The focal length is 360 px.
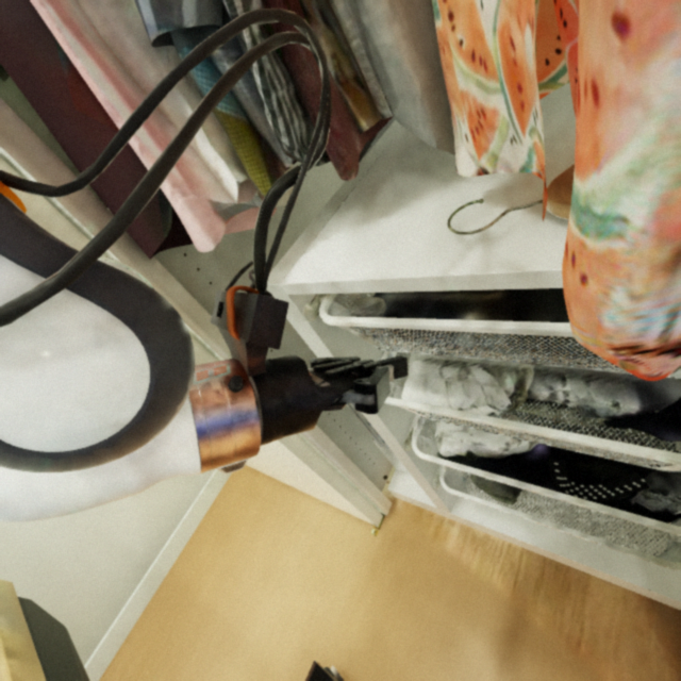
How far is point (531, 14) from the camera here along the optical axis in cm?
15.7

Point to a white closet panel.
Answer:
[314,475]

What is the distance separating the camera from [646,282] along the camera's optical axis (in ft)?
0.36

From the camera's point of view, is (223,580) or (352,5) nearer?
(352,5)

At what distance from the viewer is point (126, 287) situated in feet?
0.52

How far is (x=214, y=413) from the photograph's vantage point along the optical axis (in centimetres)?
26.8

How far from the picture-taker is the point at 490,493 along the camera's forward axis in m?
0.83

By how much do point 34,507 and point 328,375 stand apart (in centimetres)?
22.4

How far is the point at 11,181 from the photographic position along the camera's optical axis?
15.0 cm

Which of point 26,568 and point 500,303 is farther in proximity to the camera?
point 26,568

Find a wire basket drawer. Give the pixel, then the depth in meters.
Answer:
[532,328], 0.314 meters

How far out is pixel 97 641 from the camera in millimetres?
1160

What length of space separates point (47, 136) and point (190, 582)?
135.5 cm

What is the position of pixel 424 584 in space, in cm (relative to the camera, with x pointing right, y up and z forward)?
(21.5, -62.8, 92.7)

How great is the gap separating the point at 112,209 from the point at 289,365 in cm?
34.0

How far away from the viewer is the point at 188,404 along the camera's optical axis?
26.2 centimetres

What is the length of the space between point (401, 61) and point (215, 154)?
21.1 centimetres

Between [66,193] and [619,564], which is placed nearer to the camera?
[66,193]

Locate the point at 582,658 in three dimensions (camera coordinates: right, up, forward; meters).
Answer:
(0.484, -0.635, 0.721)
